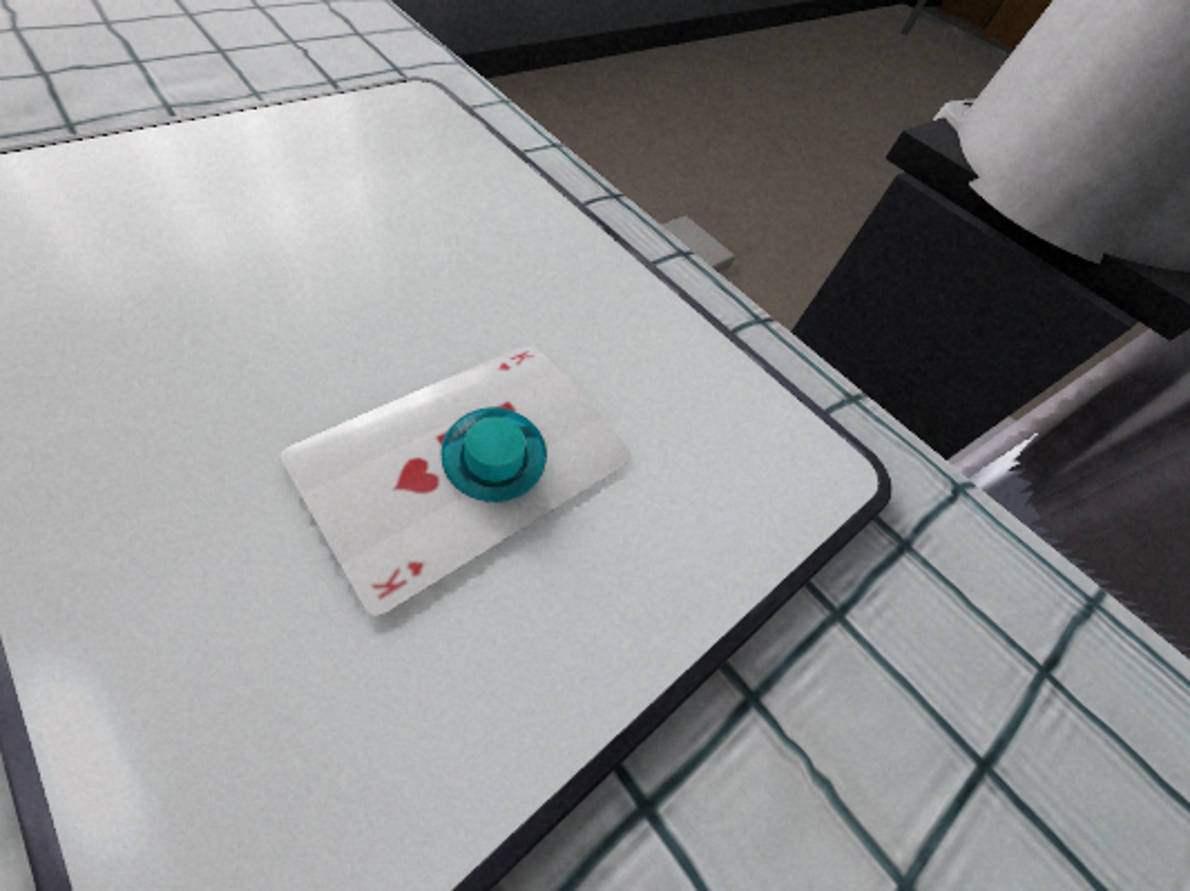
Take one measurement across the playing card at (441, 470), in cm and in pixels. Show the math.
Physical size ≈ 8.5 cm
Edges: (324, 537), (580, 391)
Size in the image = √((580 - 324)² + (537 - 391)²) = 295 px
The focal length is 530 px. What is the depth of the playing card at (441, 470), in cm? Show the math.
Distance from the camera = focal length × physical size / size in the image = 530 × 8.5 / 295 = 15.3 cm
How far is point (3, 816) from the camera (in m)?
0.105
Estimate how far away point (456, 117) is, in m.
0.262
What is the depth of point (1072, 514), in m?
0.325
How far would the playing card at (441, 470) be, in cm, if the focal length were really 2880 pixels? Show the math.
Distance from the camera = focal length × physical size / size in the image = 2880 × 8.5 / 295 = 83.0 cm
